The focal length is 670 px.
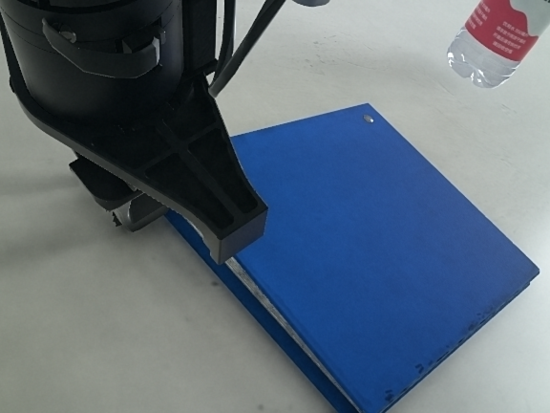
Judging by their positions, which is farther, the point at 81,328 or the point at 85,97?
the point at 81,328

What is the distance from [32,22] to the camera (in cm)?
18.5

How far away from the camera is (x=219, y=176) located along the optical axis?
22.4cm

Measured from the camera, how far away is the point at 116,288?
10.80 inches

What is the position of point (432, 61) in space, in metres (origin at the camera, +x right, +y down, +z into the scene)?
(0.144, -0.133, 0.622)

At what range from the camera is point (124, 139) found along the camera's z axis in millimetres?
224

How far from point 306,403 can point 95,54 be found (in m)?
0.165

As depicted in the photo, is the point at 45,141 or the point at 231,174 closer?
the point at 231,174

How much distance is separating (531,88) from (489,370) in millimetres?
425

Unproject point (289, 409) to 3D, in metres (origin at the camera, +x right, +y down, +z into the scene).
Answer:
(0.006, 0.081, 0.267)

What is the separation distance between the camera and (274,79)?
468 millimetres

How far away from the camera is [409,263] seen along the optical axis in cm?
34.7

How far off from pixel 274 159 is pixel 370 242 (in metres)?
0.066

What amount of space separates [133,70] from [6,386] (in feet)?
0.390

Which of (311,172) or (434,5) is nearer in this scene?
(311,172)

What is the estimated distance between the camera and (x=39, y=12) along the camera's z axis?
0.591 ft

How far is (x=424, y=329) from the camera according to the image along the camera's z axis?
317mm
